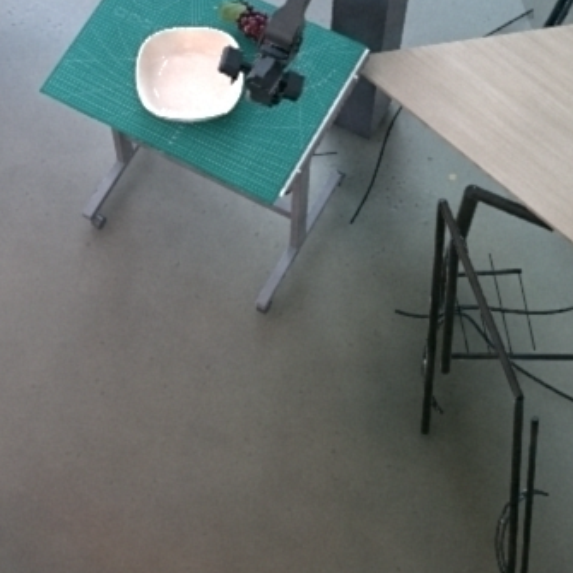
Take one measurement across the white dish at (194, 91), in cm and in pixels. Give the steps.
Real size ≈ 21.7 cm
Edges: (189, 27), (189, 121)
Size in pixels = 121 - 27 = 94 px
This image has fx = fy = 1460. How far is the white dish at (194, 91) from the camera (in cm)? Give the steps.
Distance = focal length * real size / size in pixels = 1460 * 21.7 / 94 = 337.0 cm
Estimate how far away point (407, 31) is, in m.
4.143
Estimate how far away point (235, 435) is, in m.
3.657
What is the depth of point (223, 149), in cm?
320.3
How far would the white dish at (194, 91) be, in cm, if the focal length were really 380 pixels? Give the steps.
Distance = focal length * real size / size in pixels = 380 * 21.7 / 94 = 87.7 cm
